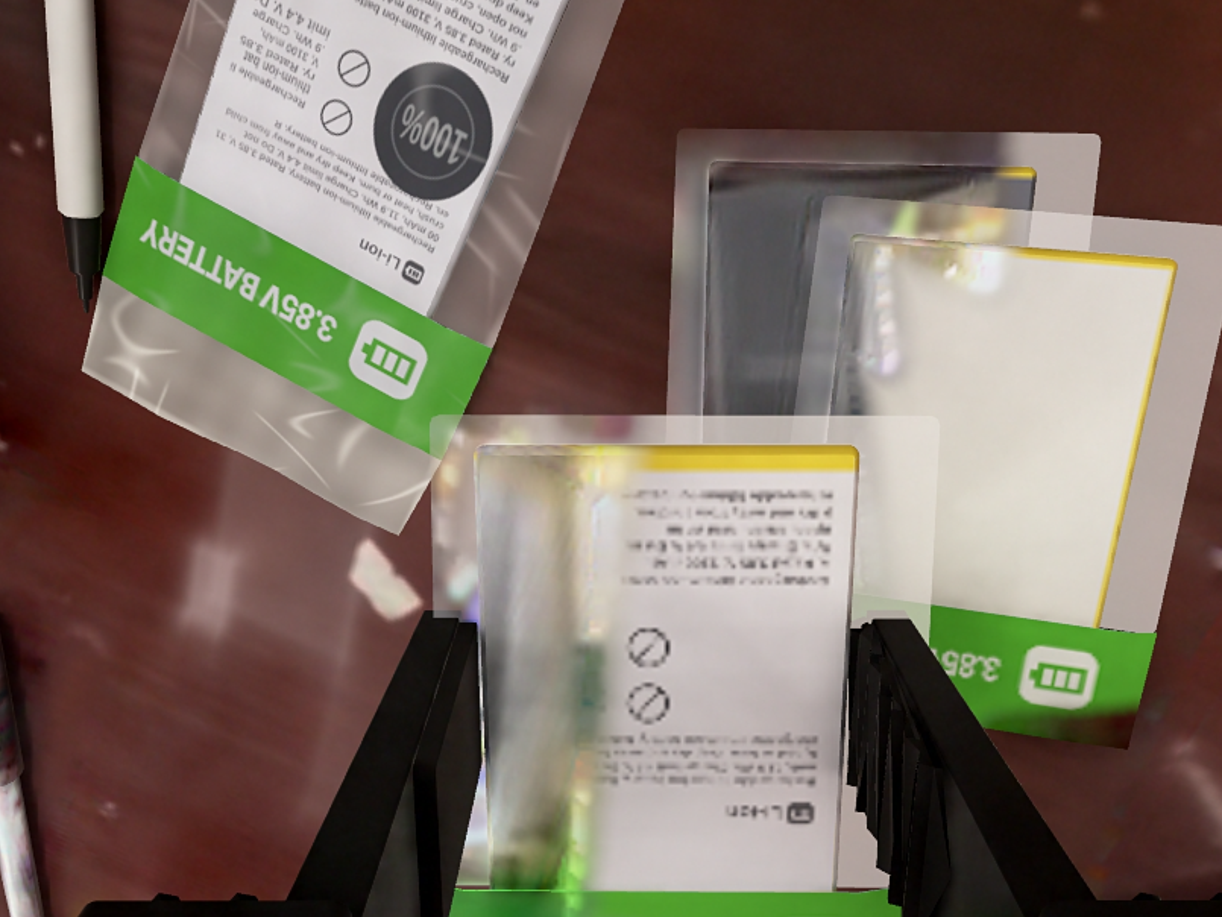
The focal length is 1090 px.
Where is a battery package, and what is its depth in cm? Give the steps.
Location: (330, 116)
Opposite edges: (161, 88), (537, 230)
Size in pixels = √((537 - 161)² + (230 - 88)²) = 402 px
Actual size ≈ 9.2 cm
Depth = focal length · actual size / size in pixels = 1090 · 9.2 / 402 = 24.9 cm
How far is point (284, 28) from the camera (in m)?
0.233
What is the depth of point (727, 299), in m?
0.232
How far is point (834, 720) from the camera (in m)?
0.185
